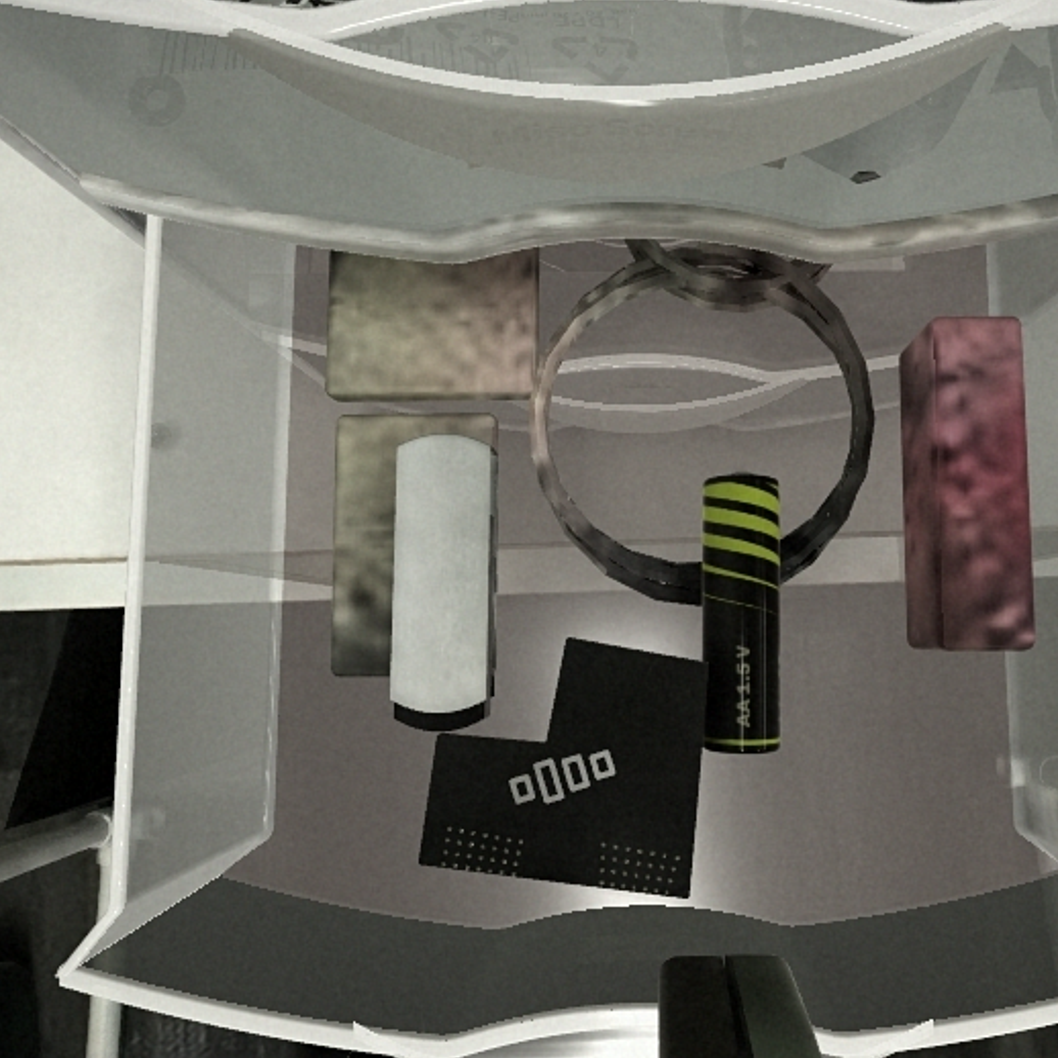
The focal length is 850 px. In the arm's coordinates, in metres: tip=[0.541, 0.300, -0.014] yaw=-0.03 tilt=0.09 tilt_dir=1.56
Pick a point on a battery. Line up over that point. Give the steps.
Battery: pixel (752, 709)
Spot straight below the gripper: (692, 871)
Gap right in the image ≈ 0.009 m
Gap up in the image ≈ 0.033 m
Image right, in the arm's axes = (cos(yaw), sin(yaw)) = (cos(-0.03), sin(-0.03)) = (1.000, -0.030)
Image up, in the arm's axes = (-sin(yaw), cos(yaw)) = (0.030, 1.000)
Move = gap right × image right + gap up × image up = 0.009 × (1.000, -0.030) + 0.033 × (0.030, 1.000) = (0.010, 0.033) m
Goal = tip + move = (0.541, 0.300) + (0.010, 0.033) = (0.551, 0.333) m
Length of the move = √(0.010² + 0.033²) = 0.034 m
Lined up before moving (within 0.02 m)? 0.034 ≥ 0.02, so no
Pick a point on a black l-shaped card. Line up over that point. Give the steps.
Black l-shaped card: pixel (636, 738)
Spot straight below the gripper: (692, 871)
Gap right in the image ≈ -0.011 m
Gap up in the image ≈ 0.028 m
Image right, in the arm's axes = (cos(yaw), sin(yaw)) = (cos(-0.03), sin(-0.03)) = (1.000, -0.030)
Image up, in the arm's axes = (-sin(yaw), cos(yaw)) = (0.030, 1.000)
Move = gap right × image right + gap up × image up = -0.011 × (1.000, -0.030) + 0.028 × (0.030, 1.000) = (-0.010, 0.028) m
Goal = tip + move = (0.541, 0.300) + (-0.010, 0.028) = (0.531, 0.328) m
Length of the move = √((-0.010)² + 0.028²) = 0.030 m
Lined up before moving (within 0.02 m)? 0.030 ≥ 0.02, so no
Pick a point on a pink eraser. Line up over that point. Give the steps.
Pink eraser: pixel (975, 540)
Spot straight below the gripper: (692, 871)
Gap right in the image ≈ 0.048 m
Gap up in the image ≈ 0.062 m
Image right, in the arm's axes = (cos(yaw), sin(yaw)) = (cos(-0.03), sin(-0.03)) = (1.000, -0.030)
Image up, in the arm's axes = (-sin(yaw), cos(yaw)) = (0.030, 1.000)
Move = gap right × image right + gap up × image up = 0.048 × (1.000, -0.030) + 0.062 × (0.030, 1.000) = (0.050, 0.061) m
Goal = tip + move = (0.541, 0.300) + (0.050, 0.061) = (0.591, 0.361) m
Length of the move = √(0.050² + 0.061²) = 0.079 m
Lined up before moving (within 0.02 m)? 0.079 ≥ 0.02, so no
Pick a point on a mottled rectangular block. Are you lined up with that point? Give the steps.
Mottled rectangular block: pixel (423, 344)
Spot straight below the gripper: (692, 871)
Gap right in the image ≈ -0.053 m
Gap up in the image ≈ 0.102 m
Image right, in the arm's axes = (cos(yaw), sin(yaw)) = (cos(-0.03), sin(-0.03)) = (1.000, -0.030)
Image up, in the arm's axes = (-sin(yaw), cos(yaw)) = (0.030, 1.000)
Move = gap right × image right + gap up × image up = -0.053 × (1.000, -0.030) + 0.102 × (0.030, 1.000) = (-0.050, 0.104) m
Goal = tip + move = (0.541, 0.300) + (-0.050, 0.104) = (0.491, 0.404) m
Length of the move = √((-0.050)² + 0.104²) = 0.115 m
Lined up (within 0.02 m)? 0.115 ≥ 0.02, so no
